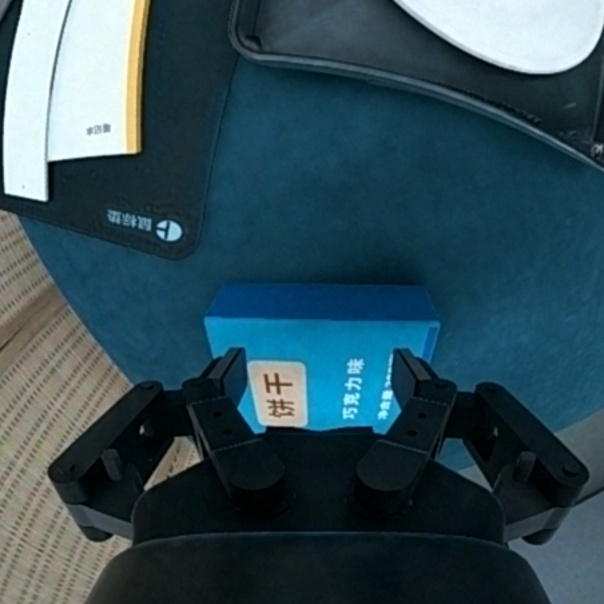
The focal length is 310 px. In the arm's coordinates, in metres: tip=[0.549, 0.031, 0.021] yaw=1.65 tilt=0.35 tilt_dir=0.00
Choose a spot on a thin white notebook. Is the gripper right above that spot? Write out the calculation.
Thin white notebook: pixel (107, 79)
Spot straight below the gripper: (322, 268)
Offset right in the picture: about -0.154 m
Offset up in the picture: about 0.163 m
Picture right, in the arm's axes = (cos(yaw), sin(yaw)) = (cos(1.65), sin(1.65)) = (-0.079, 0.997)
Picture up, in the arm's axes = (-sin(yaw), cos(yaw)) = (-0.997, -0.079)
Move = offset right * picture right + offset up * picture up = -0.154 * (-0.079, 0.997) + 0.163 * (-0.997, -0.079) = (-0.150, -0.166) m
New position = tip + move = (0.549, 0.031) + (-0.150, -0.166) = (0.399, -0.135) m
Distance to move = sqrt((-0.150)^2 + (-0.166)^2) = 0.224 m
Lined up (within 0.02 m)? 0.224 >= 0.02, so no
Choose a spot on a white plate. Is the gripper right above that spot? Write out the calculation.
White plate: pixel (479, 6)
Spot straight below the gripper: (322, 268)
Offset right in the picture: about 0.107 m
Offset up in the picture: about 0.207 m
Picture right, in the arm's axes = (cos(yaw), sin(yaw)) = (cos(1.65), sin(1.65)) = (-0.079, 0.997)
Picture up, in the arm's axes = (-sin(yaw), cos(yaw)) = (-0.997, -0.079)
Move = offset right * picture right + offset up * picture up = 0.107 * (-0.079, 0.997) + 0.207 * (-0.997, -0.079) = (-0.215, 0.090) m
New position = tip + move = (0.549, 0.031) + (-0.215, 0.090) = (0.334, 0.121) m
Distance to move = sqrt((-0.215)^2 + 0.090^2) = 0.233 m
Lined up (within 0.02 m)? 0.233 >= 0.02, so no
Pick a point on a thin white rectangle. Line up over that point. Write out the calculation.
Thin white rectangle: pixel (22, 92)
Spot straight below the gripper: (322, 268)
Offset right in the picture: about -0.255 m
Offset up in the picture: about 0.184 m
Picture right, in the arm's axes = (cos(yaw), sin(yaw)) = (cos(1.65), sin(1.65)) = (-0.079, 0.997)
Picture up, in the arm's axes = (-sin(yaw), cos(yaw)) = (-0.997, -0.079)
Move = offset right * picture right + offset up * picture up = -0.255 * (-0.079, 0.997) + 0.184 * (-0.997, -0.079) = (-0.163, -0.269) m
New position = tip + move = (0.549, 0.031) + (-0.163, -0.269) = (0.386, -0.238) m
Distance to move = sqrt((-0.163)^2 + (-0.269)^2) = 0.315 m
Lined up already (within 0.02 m)? 0.315 >= 0.02, so no
